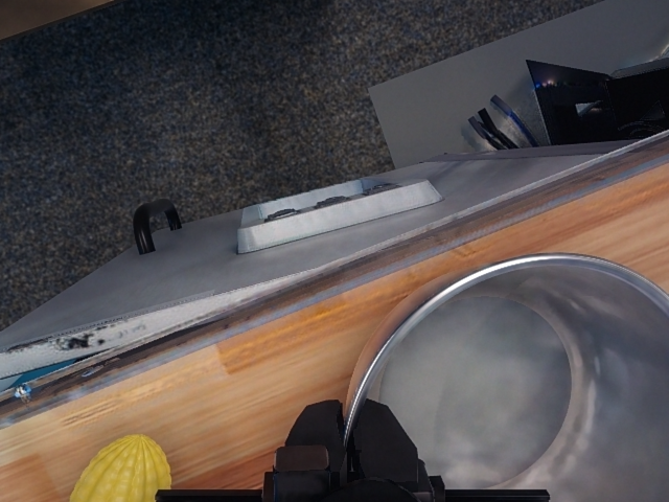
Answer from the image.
camera to the surface at [529, 442] distance pls
Round it.

23 centimetres

From this vantage point, how far off is the surface at [352, 361]? Round it.

22 centimetres

From the camera, how far is the surface at [124, 469]? Round it.

18 centimetres

How far does the surface at [106, 427] lie from the point of view of this shot? Round it.

21 centimetres

Between the surface at [443, 400] and the surface at [290, 198], which is further from where the shot was taken?

the surface at [290, 198]

Find out if the surface at [30, 452] is farther than 30 centimetres from the camera
(yes/no)

no

how far between the surface at [290, 198] and the surface at [30, 452]
Round it.

30 centimetres

